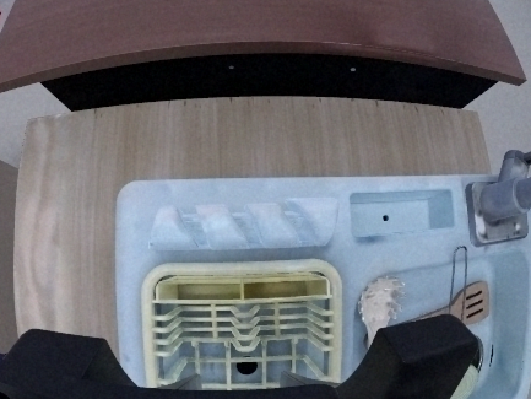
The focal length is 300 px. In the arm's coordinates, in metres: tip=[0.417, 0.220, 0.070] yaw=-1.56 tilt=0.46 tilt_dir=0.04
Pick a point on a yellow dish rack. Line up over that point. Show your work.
Yellow dish rack: pixel (276, 286)
Where the gripper would land: (240, 350)
Offset right in the picture ≈ 0.029 m
Offset up in the picture ≈ 0.041 m
Picture right, in the arm's axes = (cos(yaw), sin(yaw)) = (cos(-1.56), sin(-1.56)) = (0.011, -1.000)
Picture up, in the arm's axes = (-sin(yaw), cos(yaw)) = (1.000, 0.011)
Move = offset right × picture right + offset up × picture up = 0.029 × (0.011, -1.000) + 0.041 × (1.000, 0.011) = (0.041, -0.029) m
Goal = tip + move = (0.417, 0.220) + (0.041, -0.029) = (0.458, 0.191) m
Length of the move = √(0.041² + (-0.029)²) = 0.050 m
Lined up before moving (within 0.02 m)? 0.050 ≥ 0.02, so no
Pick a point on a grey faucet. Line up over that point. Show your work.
Grey faucet: pixel (507, 195)
Where the gripper would land: (240, 350)
Offset right in the picture ≈ 0.201 m
Offset up in the picture ≈ 0.092 m
Picture right, in the arm's axes = (cos(yaw), sin(yaw)) = (cos(-1.56), sin(-1.56)) = (0.011, -1.000)
Picture up, in the arm's axes = (-sin(yaw), cos(yaw)) = (1.000, 0.011)
Move = offset right × picture right + offset up × picture up = 0.201 × (0.011, -1.000) + 0.092 × (1.000, 0.011) = (0.094, -0.200) m
Goal = tip + move = (0.417, 0.220) + (0.094, -0.200) = (0.511, 0.020) m
Length of the move = √(0.094² + (-0.200)²) = 0.221 m
Lined up before moving (within 0.02 m)? 0.221 ≥ 0.02, so no
